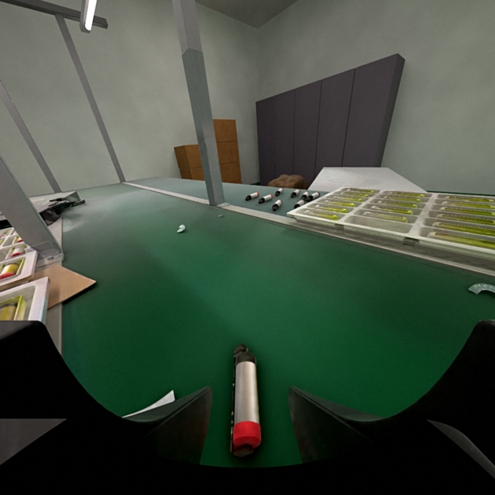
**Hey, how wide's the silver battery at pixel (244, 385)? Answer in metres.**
0.020m

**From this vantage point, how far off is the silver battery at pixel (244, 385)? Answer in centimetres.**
13.3cm

